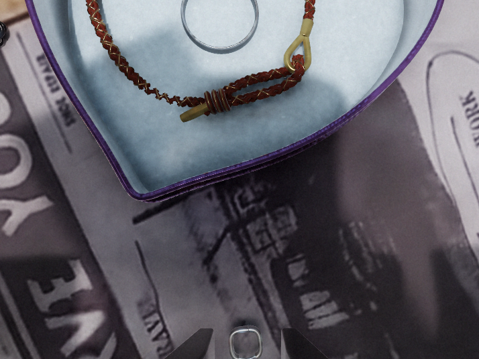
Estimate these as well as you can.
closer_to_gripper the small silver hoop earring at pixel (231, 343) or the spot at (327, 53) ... The small silver hoop earring at pixel (231, 343).
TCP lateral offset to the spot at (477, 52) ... Right: 7.9 cm.
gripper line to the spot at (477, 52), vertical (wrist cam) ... Up: 8.9 cm.
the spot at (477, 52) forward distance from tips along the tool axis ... 2.9 cm.
